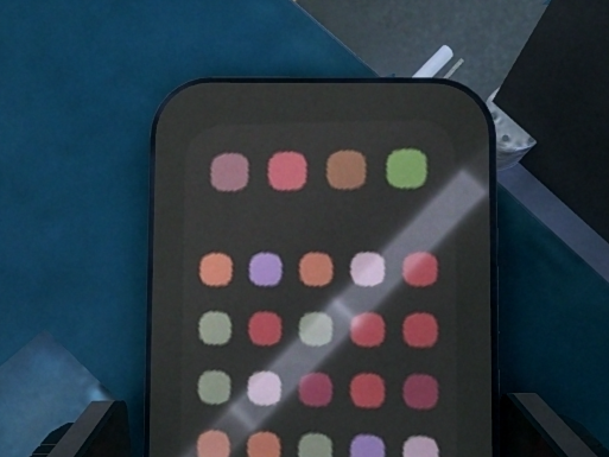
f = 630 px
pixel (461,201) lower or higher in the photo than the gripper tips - higher
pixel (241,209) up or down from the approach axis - up
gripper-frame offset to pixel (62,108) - left 6.6 centimetres; up 7.5 centimetres; forward 3.2 centimetres
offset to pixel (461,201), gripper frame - right 3.4 centimetres; up 5.3 centimetres; forward 0.5 centimetres
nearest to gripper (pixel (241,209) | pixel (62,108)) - pixel (241,209)
